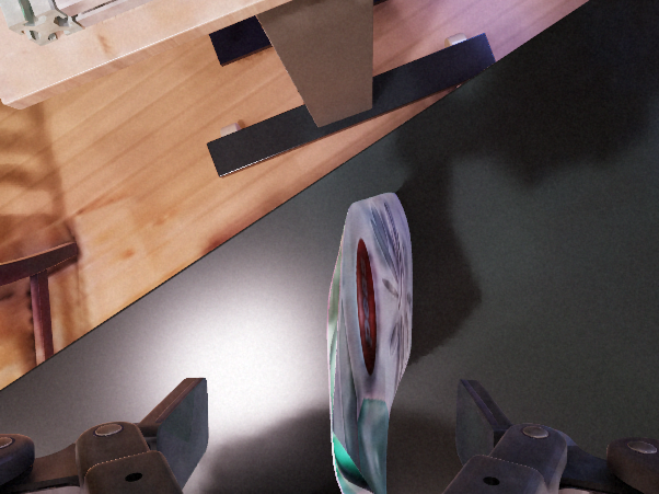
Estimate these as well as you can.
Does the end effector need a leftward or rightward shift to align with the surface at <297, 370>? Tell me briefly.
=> Looks like left.
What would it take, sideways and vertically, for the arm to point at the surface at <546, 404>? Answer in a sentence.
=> Correction is 6.1 inches right and 3.4 inches down.
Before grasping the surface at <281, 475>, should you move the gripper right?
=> nope
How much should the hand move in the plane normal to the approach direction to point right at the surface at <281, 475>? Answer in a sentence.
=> It's 1.9 inches left and 5.8 inches down.
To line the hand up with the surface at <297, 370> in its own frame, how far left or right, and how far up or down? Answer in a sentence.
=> It's 1.4 inches left and 2.5 inches down.
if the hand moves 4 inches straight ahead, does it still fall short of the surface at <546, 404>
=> yep
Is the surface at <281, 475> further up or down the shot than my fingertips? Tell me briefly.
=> The surface at <281, 475> is further down in the shot.
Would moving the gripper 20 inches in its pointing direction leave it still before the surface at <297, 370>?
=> nope
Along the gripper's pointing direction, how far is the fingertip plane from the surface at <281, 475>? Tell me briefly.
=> Roughly 8.9 inches ahead of the tips.
